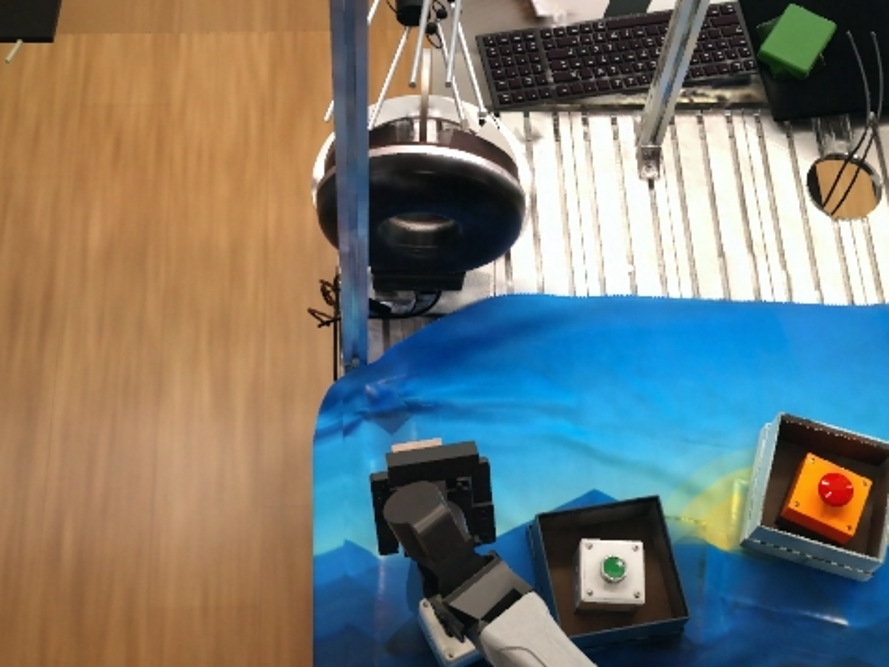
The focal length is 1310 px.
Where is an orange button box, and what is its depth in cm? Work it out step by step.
Position in the image: (834, 503)
Edge pixels: (786, 486), (859, 517)
Span in the image = √((859 − 786)² + (517 − 486)²) = 79 px
Real span ≈ 9.2 cm
Depth = focal length × real span ÷ span in the image = 1310 × 9.2 ÷ 79 = 152.6 cm
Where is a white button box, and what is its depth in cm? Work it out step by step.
Position in the image: (621, 578)
Edge pixels: (608, 540), (608, 616)
Span in the image = 616 − 540 = 76 px
Real span ≈ 9.0 cm
Depth = focal length × real span ÷ span in the image = 1310 × 9.0 ÷ 76 = 155.1 cm
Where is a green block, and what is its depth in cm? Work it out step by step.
Position in the image: (783, 38)
Edge pixels: (758, 33), (821, 51)
Span in the image = √((821 − 758)² + (51 − 33)²) = 66 px
Real span ≈ 9.2 cm
Depth = focal length × real span ÷ span in the image = 1310 × 9.2 ÷ 66 = 182.6 cm
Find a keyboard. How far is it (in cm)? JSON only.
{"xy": [569, 64], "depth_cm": 182.5}
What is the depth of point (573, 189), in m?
1.744
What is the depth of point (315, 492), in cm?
155.5
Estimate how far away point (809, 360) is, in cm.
164.6
